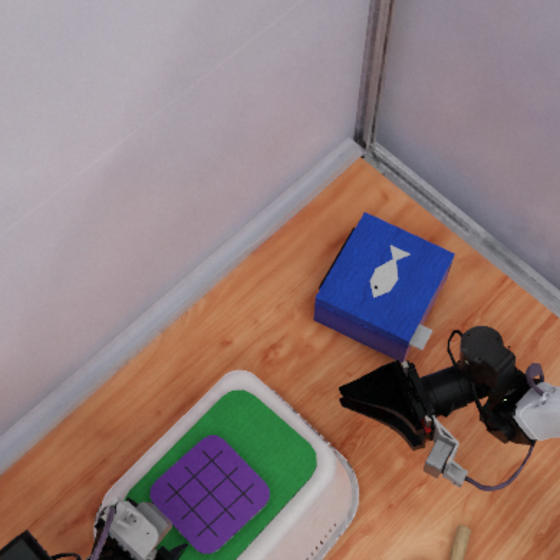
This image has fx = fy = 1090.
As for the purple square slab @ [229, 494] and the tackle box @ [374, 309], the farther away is the tackle box.
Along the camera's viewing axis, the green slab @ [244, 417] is 144cm out.
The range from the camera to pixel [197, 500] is 139cm.
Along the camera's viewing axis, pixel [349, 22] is 157cm out.
